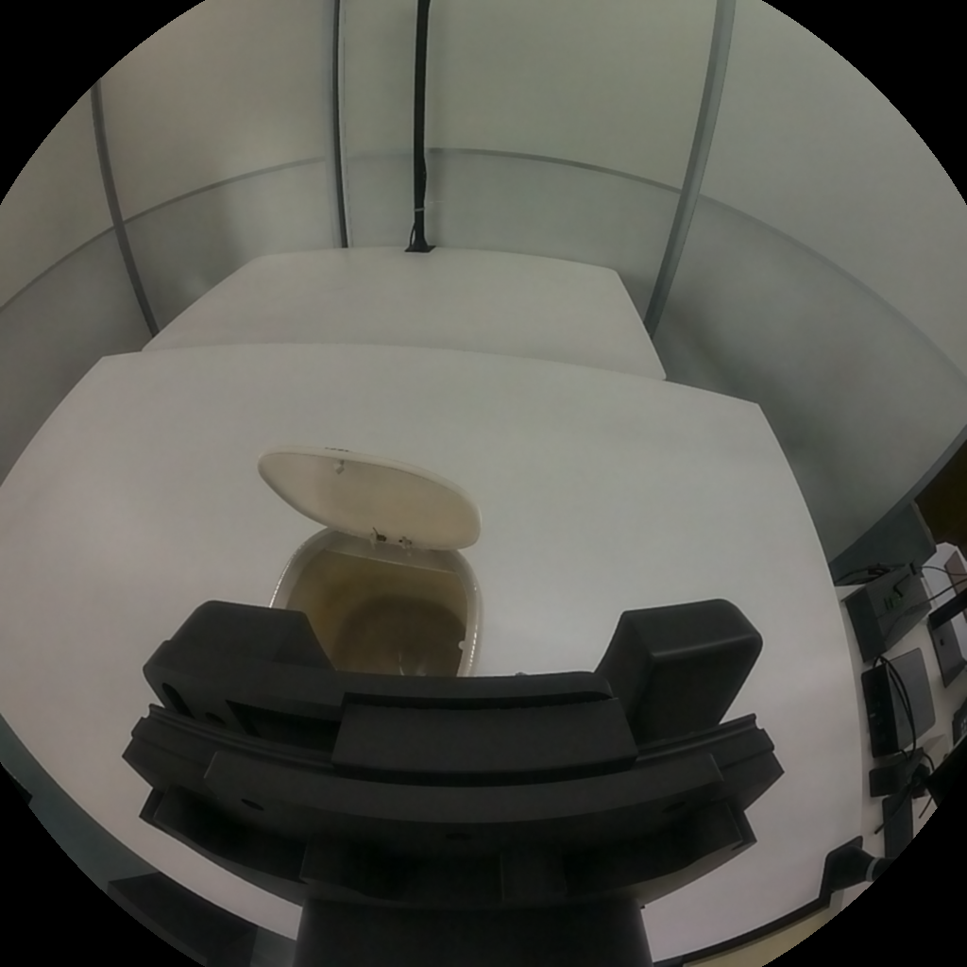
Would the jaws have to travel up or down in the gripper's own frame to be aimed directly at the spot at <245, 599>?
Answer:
down
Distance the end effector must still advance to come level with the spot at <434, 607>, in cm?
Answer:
17
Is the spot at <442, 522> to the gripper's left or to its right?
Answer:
left
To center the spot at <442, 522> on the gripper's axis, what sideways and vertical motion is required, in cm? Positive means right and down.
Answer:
[-1, -4]
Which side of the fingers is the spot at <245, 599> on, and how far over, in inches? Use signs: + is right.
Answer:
-9
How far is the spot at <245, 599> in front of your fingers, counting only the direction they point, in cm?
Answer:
17
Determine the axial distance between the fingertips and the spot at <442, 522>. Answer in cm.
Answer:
7
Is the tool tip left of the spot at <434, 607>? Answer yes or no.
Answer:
no
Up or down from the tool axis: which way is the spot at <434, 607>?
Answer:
down
